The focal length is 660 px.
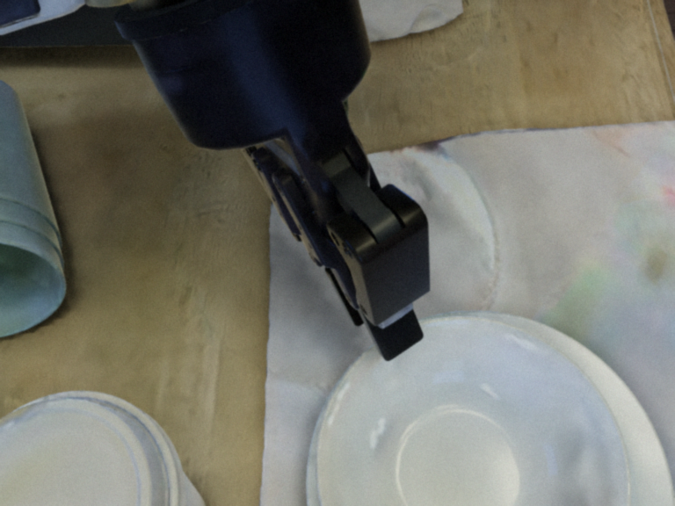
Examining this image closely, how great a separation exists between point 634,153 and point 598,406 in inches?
7.34

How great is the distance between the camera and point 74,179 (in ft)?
1.45

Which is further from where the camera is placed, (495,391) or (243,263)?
(243,263)

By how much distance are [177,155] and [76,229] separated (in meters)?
0.08

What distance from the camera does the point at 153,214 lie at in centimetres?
42.4

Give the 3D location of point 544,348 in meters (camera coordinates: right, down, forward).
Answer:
(0.099, 0.045, 0.312)

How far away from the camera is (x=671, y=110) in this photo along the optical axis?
1.402 ft

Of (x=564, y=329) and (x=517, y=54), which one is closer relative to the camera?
(x=564, y=329)

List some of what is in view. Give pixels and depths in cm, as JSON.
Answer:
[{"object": "cup", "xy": [6, 213], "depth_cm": 34.2}]

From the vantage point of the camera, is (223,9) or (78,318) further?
(78,318)

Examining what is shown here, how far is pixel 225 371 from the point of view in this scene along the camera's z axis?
14.63 inches

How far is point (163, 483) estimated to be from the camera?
9.35 inches

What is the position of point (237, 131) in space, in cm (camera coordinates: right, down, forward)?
(-3.2, -3.9, 21.2)

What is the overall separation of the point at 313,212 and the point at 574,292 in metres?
0.20

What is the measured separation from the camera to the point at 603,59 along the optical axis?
0.45 meters

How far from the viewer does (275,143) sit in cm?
23.6

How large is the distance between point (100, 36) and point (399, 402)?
0.32 meters

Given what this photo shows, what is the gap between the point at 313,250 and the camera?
0.26 metres
